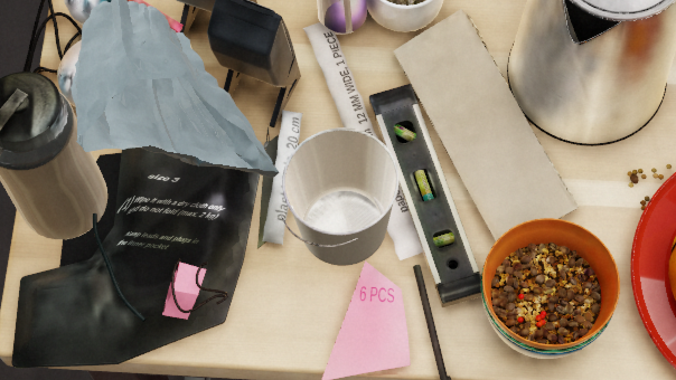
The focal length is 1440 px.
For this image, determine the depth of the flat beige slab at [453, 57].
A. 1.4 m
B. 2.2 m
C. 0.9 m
A. 1.4 m
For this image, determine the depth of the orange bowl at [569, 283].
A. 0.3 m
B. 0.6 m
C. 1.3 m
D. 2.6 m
C. 1.3 m
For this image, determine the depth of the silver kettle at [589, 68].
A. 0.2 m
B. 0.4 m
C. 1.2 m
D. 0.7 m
C. 1.2 m
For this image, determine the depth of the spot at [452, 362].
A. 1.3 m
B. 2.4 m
A. 1.3 m
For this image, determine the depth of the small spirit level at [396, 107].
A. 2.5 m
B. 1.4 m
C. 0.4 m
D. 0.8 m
B. 1.4 m
